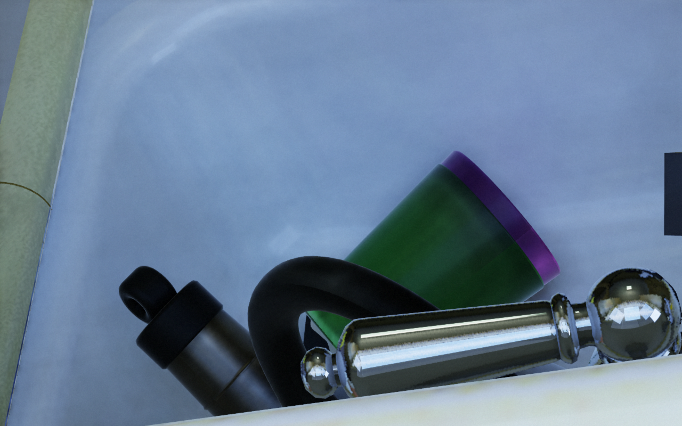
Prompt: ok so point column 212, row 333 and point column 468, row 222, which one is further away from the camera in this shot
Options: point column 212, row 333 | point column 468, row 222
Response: point column 468, row 222

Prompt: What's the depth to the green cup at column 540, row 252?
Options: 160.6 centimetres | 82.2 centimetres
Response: 82.2 centimetres

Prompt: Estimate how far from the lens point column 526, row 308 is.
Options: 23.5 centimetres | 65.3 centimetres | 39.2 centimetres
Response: 39.2 centimetres

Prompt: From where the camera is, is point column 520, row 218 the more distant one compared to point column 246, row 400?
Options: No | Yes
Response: Yes

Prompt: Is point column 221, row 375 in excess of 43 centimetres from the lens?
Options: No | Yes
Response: Yes

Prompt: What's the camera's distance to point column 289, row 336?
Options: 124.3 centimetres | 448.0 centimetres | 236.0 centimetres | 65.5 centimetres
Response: 65.5 centimetres

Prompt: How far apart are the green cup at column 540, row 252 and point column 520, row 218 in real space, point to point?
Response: 1.9 centimetres.

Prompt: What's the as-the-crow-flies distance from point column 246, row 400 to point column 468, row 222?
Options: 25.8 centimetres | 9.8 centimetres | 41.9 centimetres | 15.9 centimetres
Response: 15.9 centimetres

